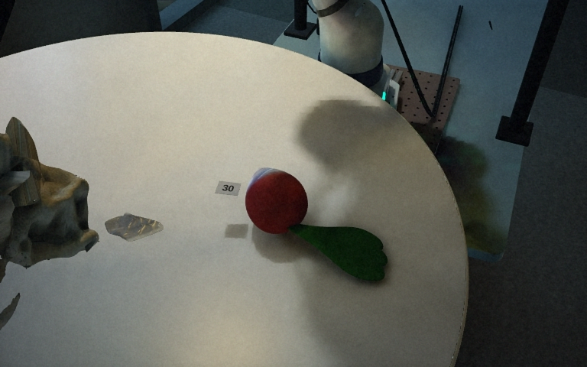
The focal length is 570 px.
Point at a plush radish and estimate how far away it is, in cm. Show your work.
Location: (272, 210)
Edges: (247, 188), (387, 257)
Apparent size = √((387 − 247)² + (257 − 188)²) = 156 px
Real size ≈ 18.2 cm
Depth = focal length × real size ÷ apparent size = 570 × 18.2 ÷ 156 = 66.5 cm
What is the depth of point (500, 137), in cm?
112.5
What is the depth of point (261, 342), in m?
0.594
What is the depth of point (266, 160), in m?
0.794
